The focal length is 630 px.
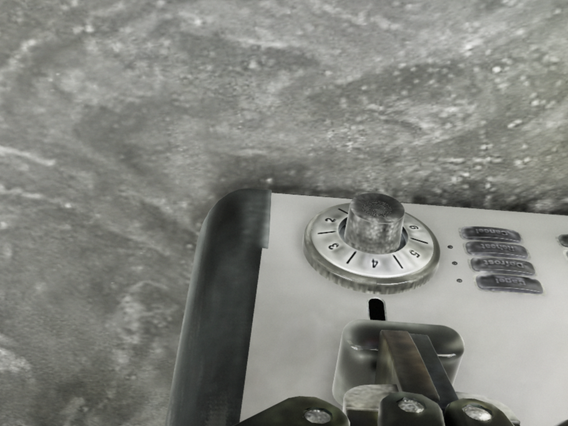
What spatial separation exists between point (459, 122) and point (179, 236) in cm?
14.1

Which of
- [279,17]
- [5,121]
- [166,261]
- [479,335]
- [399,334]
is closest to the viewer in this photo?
[399,334]

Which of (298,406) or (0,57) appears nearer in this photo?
(298,406)

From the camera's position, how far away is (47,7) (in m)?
0.248

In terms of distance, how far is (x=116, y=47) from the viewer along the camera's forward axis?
0.256 meters

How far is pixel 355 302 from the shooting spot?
0.721 ft

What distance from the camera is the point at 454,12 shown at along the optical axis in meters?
0.241

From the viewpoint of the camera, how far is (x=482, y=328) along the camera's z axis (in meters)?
0.213

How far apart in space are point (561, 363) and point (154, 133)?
18.4cm

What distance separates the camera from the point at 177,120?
0.273m

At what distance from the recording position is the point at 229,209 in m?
0.264

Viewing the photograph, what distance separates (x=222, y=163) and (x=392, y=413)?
184mm

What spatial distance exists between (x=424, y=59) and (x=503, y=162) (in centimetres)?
6.1

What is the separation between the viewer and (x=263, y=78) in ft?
0.853

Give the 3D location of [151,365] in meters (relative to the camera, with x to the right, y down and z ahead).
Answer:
(-0.076, 0.088, 0.362)

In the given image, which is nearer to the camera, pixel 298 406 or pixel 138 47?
pixel 298 406

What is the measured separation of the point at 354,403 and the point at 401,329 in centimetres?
4.5

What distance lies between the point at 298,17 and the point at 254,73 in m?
0.029

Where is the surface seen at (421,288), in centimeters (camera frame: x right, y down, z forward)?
(5.0, 2.7, 22.8)

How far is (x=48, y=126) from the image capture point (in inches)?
10.93

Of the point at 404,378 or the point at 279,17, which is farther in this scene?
the point at 279,17

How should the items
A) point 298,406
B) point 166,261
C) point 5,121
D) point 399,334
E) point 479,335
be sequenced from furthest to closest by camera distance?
point 166,261 → point 5,121 → point 479,335 → point 399,334 → point 298,406

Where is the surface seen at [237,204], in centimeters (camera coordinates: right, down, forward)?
(-2.0, -0.4, 26.6)
